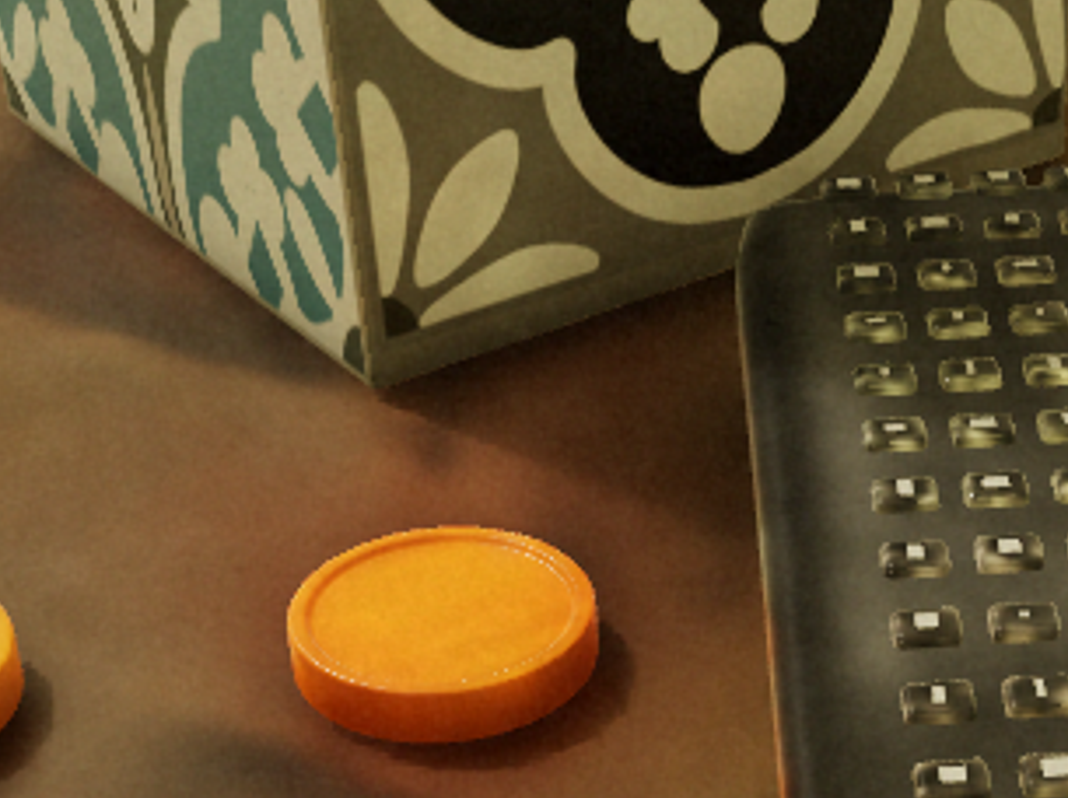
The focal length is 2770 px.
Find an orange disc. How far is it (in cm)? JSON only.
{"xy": [390, 673], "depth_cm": 27.8}
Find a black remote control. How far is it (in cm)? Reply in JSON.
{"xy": [1034, 792], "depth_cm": 23.3}
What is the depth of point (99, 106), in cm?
37.2
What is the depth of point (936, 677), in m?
0.248
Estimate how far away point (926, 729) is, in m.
0.241
